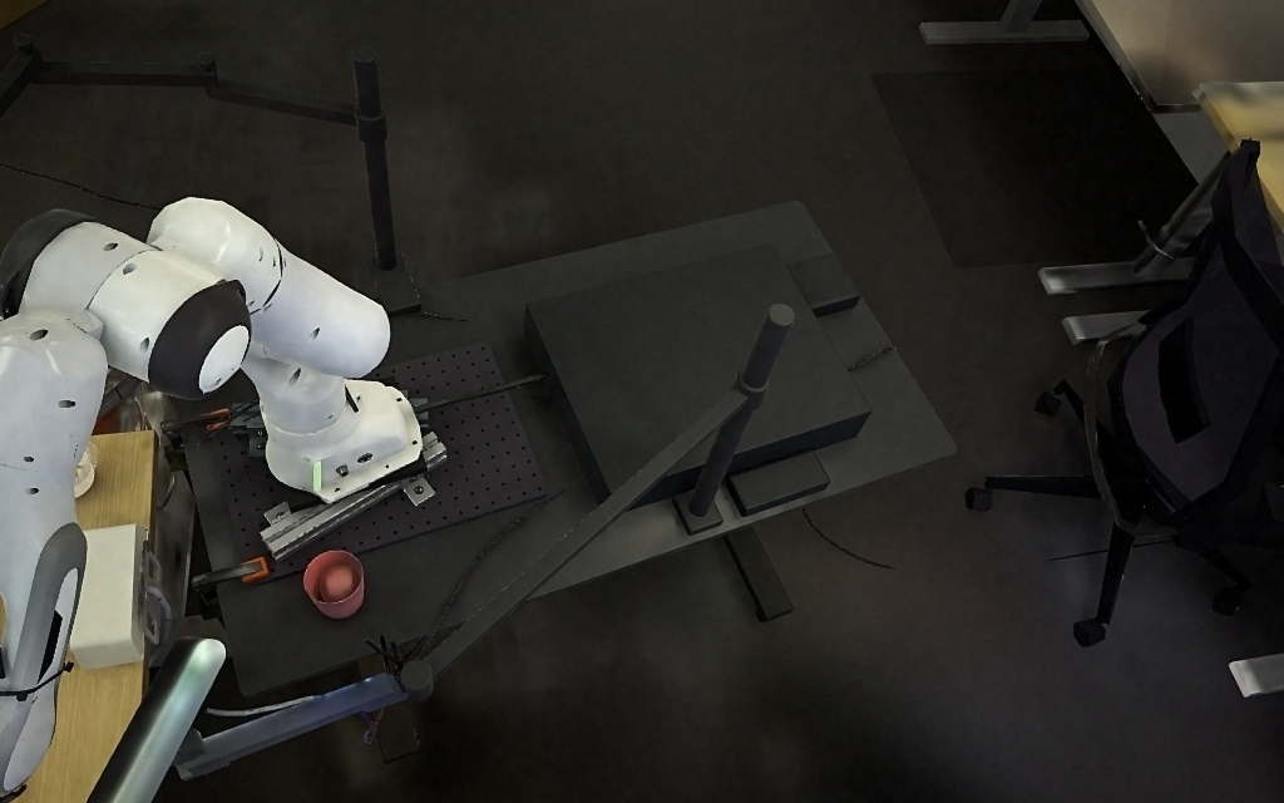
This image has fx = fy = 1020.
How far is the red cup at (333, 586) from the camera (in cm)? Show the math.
Real span ≈ 9.6 cm
Edge pixels: (333, 551), (333, 618)
Span in the image = 618 - 551 = 67 px
Depth = focal length * real span / span in the image = 1020 * 9.6 / 67 = 146.1 cm
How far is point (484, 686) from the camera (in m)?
2.166
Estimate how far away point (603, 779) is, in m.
2.101
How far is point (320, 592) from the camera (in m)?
1.474
